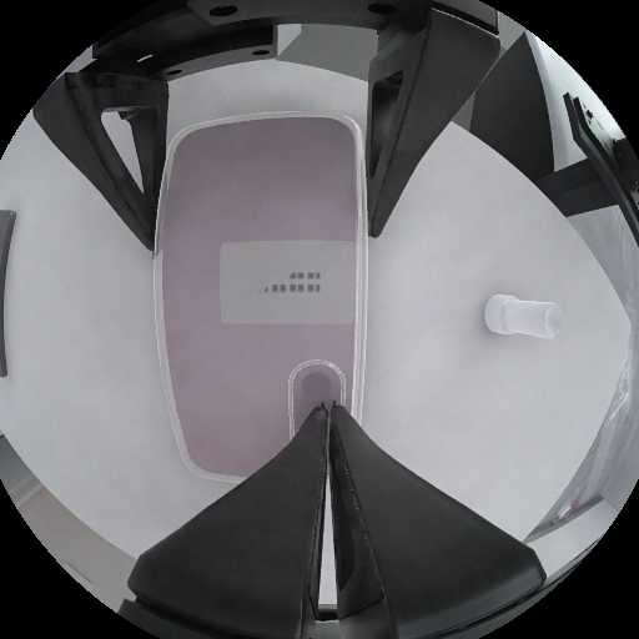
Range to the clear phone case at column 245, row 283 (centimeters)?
7.6

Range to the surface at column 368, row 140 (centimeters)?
7.3

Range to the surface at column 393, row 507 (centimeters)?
2.7

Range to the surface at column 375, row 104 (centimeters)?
6.5

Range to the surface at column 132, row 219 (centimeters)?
6.2

